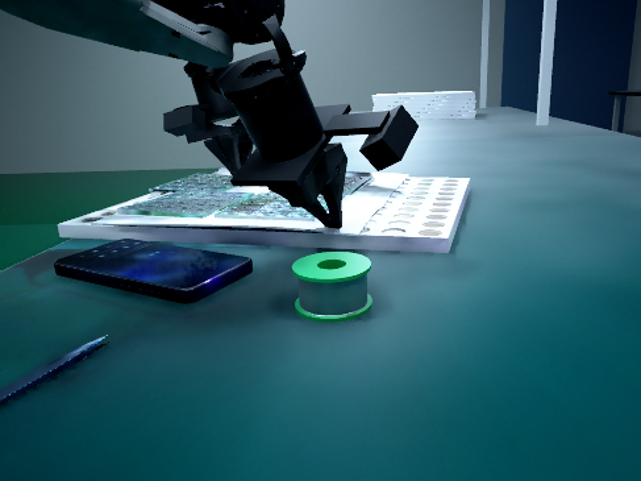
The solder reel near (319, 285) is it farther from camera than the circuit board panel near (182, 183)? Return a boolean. false
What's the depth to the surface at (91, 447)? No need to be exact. That's 23 centimeters.
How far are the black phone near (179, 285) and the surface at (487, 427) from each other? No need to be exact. I'd say 24 centimeters.
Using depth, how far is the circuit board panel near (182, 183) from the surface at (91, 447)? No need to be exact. It comes to 54 centimeters.
